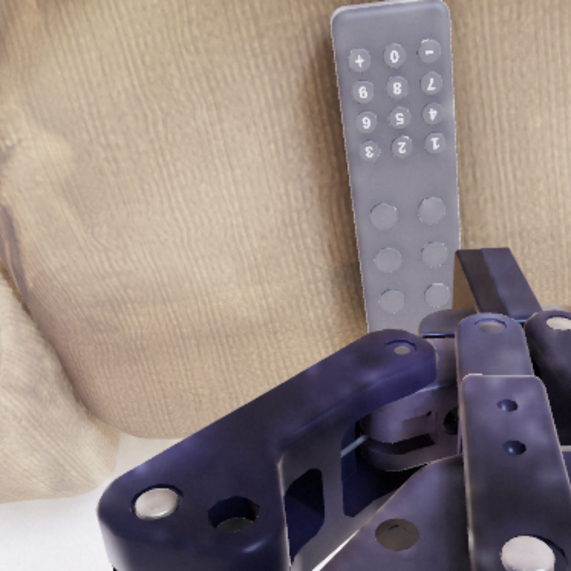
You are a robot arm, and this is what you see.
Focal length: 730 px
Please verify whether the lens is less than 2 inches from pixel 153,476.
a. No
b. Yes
a
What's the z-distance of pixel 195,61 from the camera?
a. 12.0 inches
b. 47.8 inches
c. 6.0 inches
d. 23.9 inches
a
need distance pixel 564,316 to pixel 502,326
0.4 inches.
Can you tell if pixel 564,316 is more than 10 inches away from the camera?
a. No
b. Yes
a
